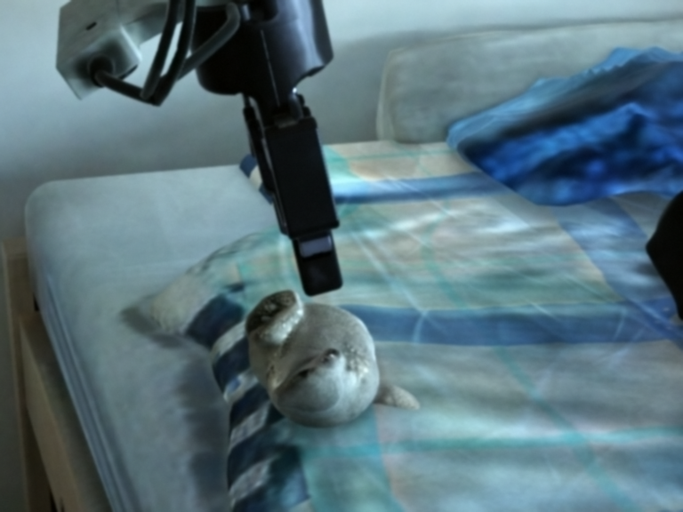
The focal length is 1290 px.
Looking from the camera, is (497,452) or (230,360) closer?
(497,452)

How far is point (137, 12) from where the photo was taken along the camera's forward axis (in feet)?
2.090

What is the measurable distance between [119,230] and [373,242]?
0.250 meters

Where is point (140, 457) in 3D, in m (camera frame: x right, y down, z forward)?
(-0.126, 0.126, 0.807)

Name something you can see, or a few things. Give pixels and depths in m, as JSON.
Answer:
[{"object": "blue pillow", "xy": [616, 134], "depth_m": 1.131}]

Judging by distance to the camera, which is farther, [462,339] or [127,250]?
[127,250]

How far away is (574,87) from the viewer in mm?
1283

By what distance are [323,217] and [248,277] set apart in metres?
0.308

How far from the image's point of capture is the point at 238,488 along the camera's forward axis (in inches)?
28.60

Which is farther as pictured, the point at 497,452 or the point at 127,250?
the point at 127,250

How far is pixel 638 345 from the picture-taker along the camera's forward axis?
0.866m

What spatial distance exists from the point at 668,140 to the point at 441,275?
27.6cm

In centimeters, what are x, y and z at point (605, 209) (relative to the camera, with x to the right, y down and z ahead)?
(23.3, -4.1, 113.5)

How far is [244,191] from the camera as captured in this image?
4.135 feet

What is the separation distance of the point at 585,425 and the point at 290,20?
293mm

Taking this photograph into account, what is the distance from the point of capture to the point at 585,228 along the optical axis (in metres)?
1.088

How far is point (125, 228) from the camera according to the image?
115.7cm

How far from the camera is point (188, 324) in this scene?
93.8cm
